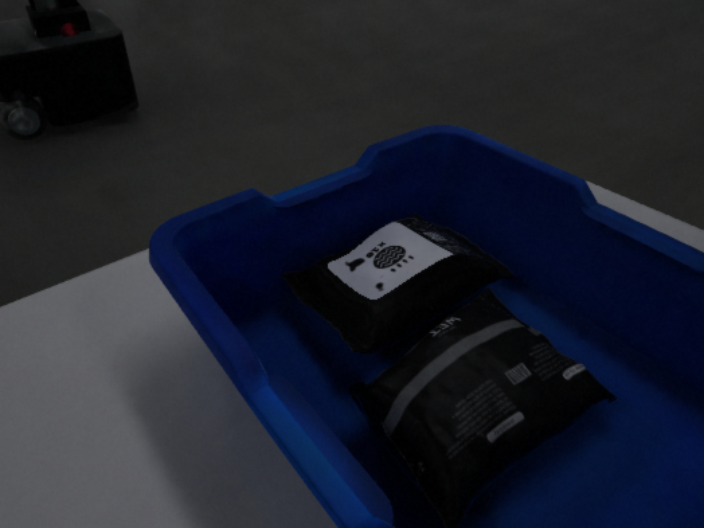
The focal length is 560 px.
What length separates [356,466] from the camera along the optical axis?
200mm

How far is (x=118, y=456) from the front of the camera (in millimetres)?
278

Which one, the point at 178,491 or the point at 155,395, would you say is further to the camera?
the point at 155,395

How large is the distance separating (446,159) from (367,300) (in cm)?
13.8

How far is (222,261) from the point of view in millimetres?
323

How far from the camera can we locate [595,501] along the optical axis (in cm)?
26.3

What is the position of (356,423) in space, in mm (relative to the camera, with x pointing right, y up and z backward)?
(2, -83, -292)

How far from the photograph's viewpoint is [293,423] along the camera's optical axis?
0.21 metres

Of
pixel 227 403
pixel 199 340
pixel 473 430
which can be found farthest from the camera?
pixel 199 340

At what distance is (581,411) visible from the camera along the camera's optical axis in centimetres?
27.6

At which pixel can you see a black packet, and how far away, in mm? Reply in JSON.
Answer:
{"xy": [363, 285], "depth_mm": 329}

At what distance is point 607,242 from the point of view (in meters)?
0.33

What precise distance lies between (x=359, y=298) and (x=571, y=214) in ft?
0.46

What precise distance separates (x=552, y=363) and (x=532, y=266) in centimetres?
10.2

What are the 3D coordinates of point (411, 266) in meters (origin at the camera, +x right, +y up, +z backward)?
(0.035, -0.001, -0.325)

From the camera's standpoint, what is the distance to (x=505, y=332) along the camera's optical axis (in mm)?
289

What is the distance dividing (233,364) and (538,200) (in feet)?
0.74

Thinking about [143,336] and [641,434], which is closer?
[641,434]
